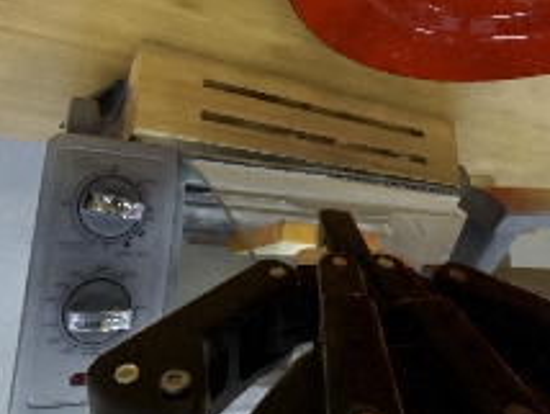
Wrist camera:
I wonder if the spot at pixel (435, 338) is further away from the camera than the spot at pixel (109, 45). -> no
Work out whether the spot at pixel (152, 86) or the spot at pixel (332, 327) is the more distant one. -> The spot at pixel (152, 86) sits farther back.
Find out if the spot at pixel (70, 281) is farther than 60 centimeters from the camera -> no
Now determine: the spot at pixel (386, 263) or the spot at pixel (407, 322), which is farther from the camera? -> The spot at pixel (386, 263) sits farther back.
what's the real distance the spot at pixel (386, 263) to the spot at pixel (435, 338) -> About 4 centimeters, straight-line.
